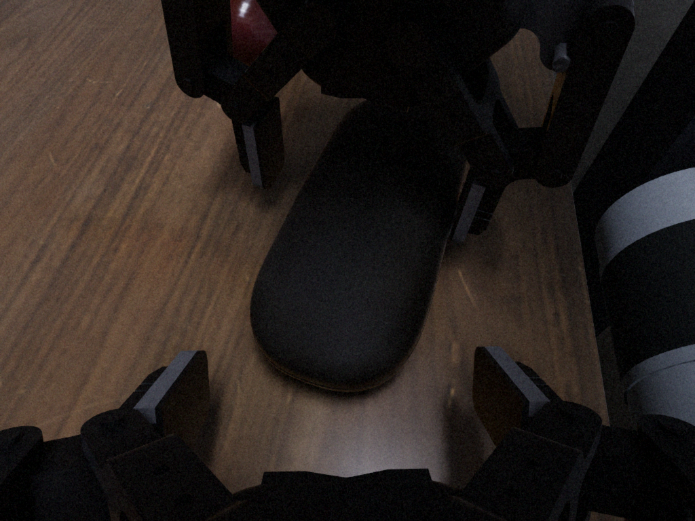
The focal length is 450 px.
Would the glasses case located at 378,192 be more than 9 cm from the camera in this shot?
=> Yes
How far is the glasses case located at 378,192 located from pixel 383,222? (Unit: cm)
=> 1.6 cm
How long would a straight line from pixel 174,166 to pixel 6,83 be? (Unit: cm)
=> 14.2 cm
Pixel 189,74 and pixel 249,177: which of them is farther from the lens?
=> Pixel 249,177
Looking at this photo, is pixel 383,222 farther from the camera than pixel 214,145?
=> No
